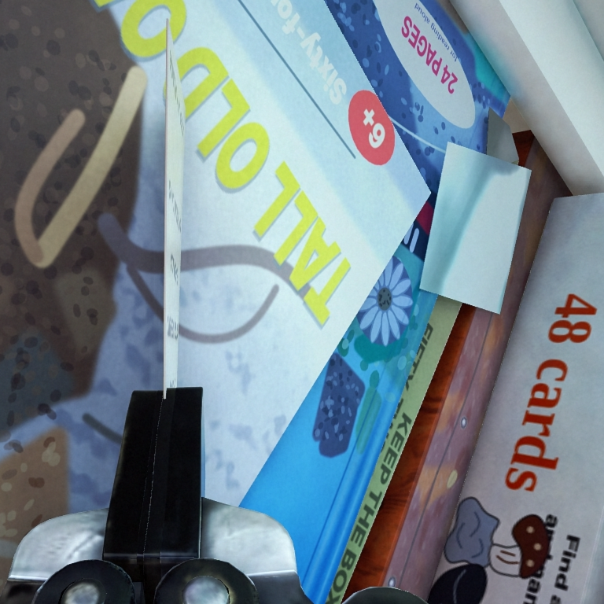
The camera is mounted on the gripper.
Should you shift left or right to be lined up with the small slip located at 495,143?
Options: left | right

right

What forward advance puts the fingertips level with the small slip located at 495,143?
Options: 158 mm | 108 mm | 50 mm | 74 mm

158 mm

